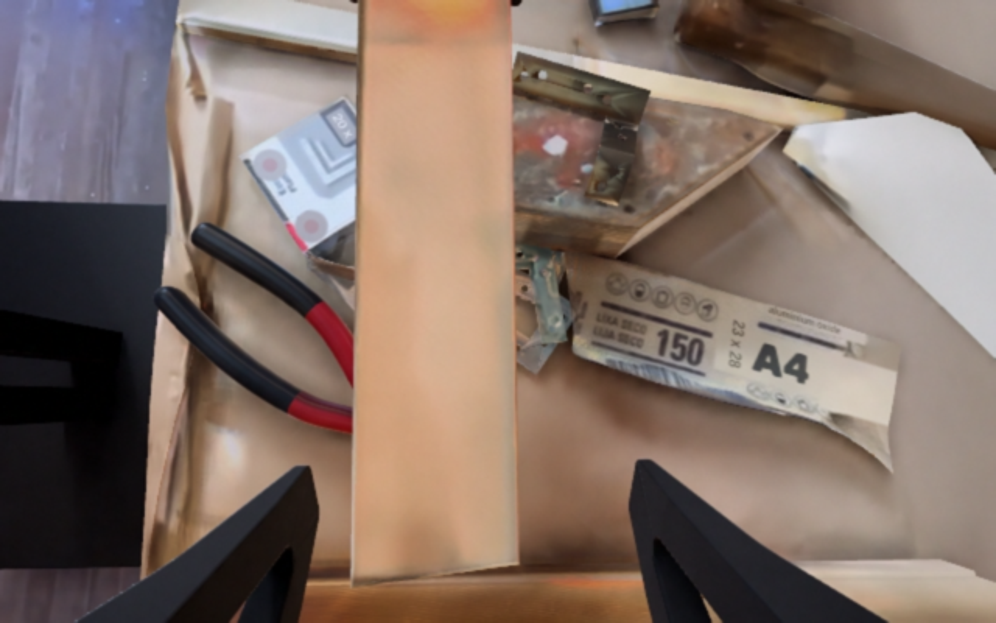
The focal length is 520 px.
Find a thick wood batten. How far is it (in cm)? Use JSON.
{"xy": [411, 248], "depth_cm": 14.2}
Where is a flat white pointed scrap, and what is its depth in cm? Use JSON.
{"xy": [934, 197], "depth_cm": 27.6}
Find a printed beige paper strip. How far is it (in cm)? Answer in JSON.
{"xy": [732, 363], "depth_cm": 25.9}
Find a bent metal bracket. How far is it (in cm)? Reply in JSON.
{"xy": [561, 80], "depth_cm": 23.5}
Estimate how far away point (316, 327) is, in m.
0.238
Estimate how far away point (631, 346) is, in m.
0.257
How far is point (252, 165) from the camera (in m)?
0.234
